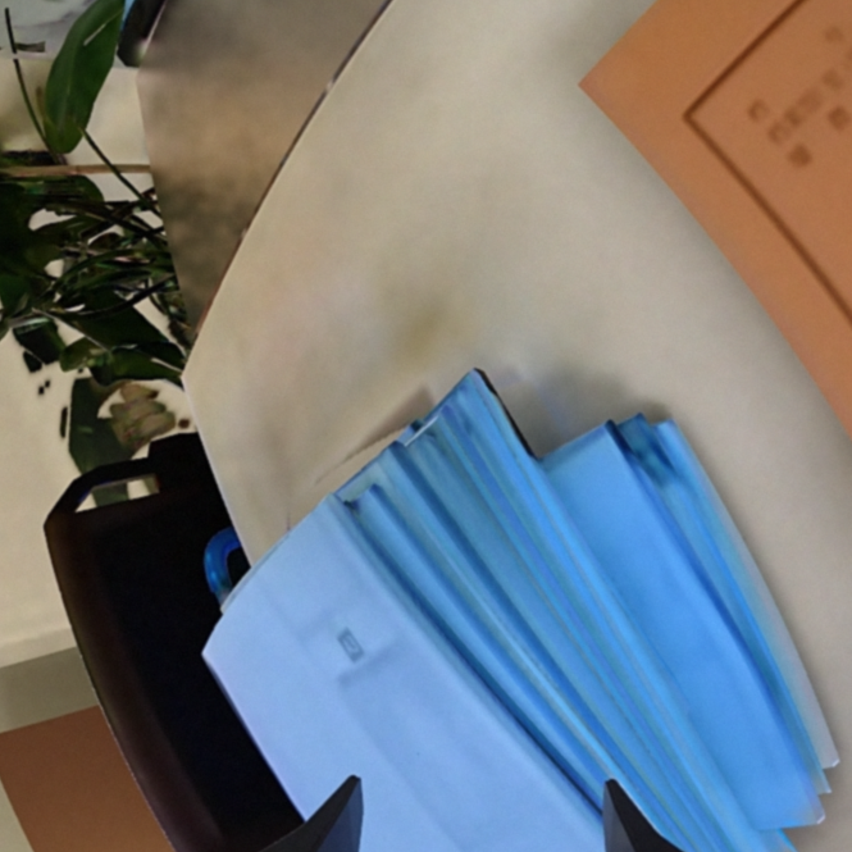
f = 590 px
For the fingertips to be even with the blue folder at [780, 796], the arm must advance 3.5 inches.
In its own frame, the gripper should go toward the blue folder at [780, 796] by 5.2 inches right and 2.7 inches down.
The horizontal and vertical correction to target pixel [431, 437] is 0.9 inches left and 3.9 inches up.
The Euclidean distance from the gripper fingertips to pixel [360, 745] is 5.7 inches.
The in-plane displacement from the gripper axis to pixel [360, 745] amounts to 2.4 inches left and 1.9 inches down.
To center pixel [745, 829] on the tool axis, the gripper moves 4.8 inches right and 3.7 inches down.
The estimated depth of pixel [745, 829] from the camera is 8.3 inches.
